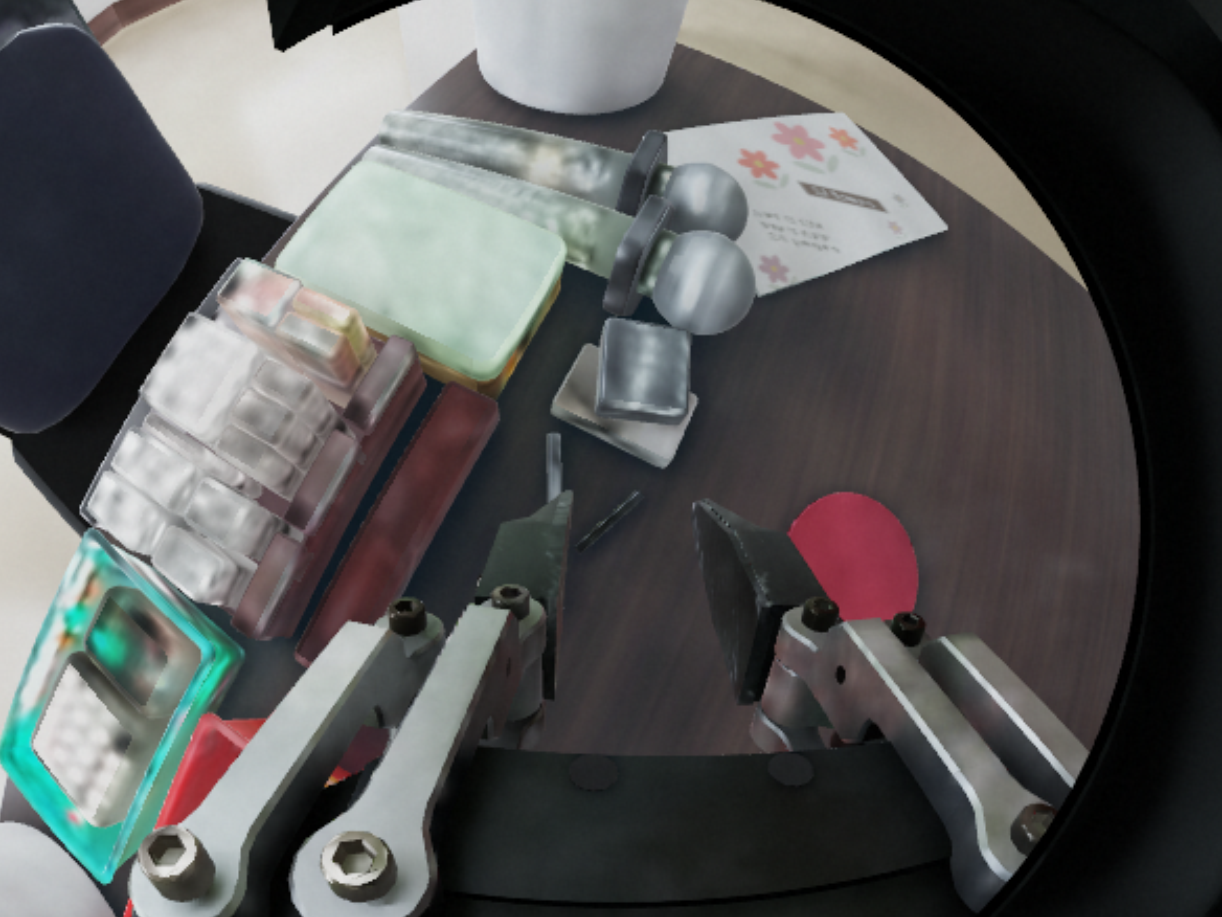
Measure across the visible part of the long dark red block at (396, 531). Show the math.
Physical span ≈ 3.1 cm
Endpoints: (366, 515), (426, 548)
Apparent span = √((426 − 366)² + (548 − 515)²) = 68 px
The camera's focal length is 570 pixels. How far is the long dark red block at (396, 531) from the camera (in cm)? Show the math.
Depth = focal length × physical span ÷ apparent span = 570 × 3.1 ÷ 68 = 26.0 cm
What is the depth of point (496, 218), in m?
0.266
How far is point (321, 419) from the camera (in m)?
0.220
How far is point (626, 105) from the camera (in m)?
0.347
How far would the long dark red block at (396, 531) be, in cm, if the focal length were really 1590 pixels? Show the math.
Depth = focal length × physical span ÷ apparent span = 1590 × 3.1 ÷ 68 = 72.5 cm
